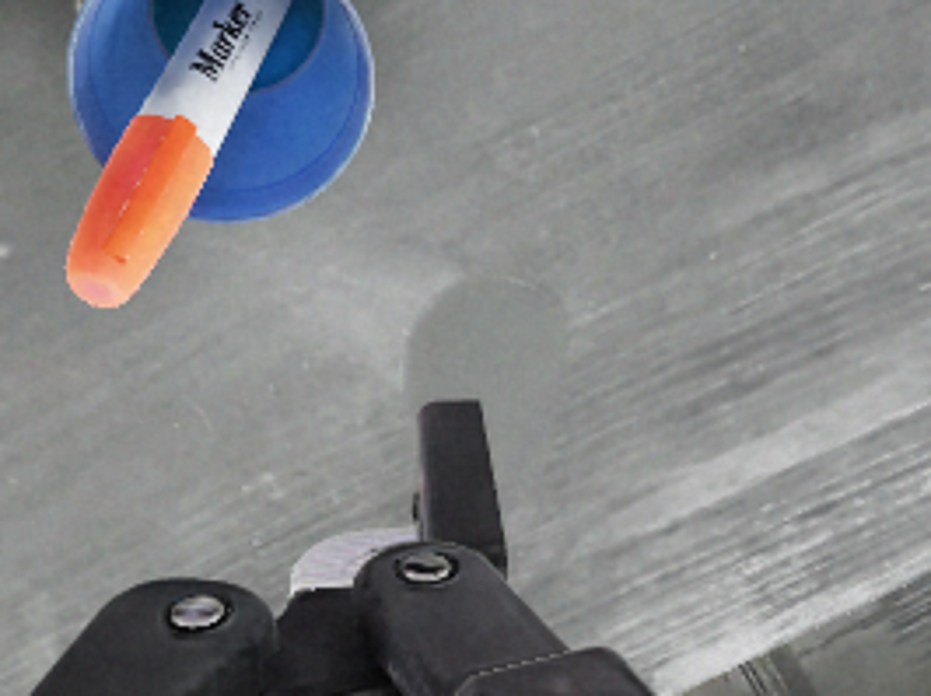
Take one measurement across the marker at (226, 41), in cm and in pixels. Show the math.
True span: about 2.0 cm
Opposite edges: (193, 24), (262, 59)
Span in the image = sqrt((262 - 193)^2 + (59 - 24)^2) = 77 px
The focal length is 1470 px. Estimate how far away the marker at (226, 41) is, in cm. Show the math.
Distance = focal length * true span / span in the image = 1470 * 2.0 / 77 = 38.2 cm
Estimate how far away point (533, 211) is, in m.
0.474
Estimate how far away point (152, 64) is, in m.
0.425
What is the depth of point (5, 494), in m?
0.495
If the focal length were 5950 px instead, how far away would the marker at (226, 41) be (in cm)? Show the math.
Distance = focal length * true span / span in the image = 5950 * 2.0 / 77 = 154.5 cm
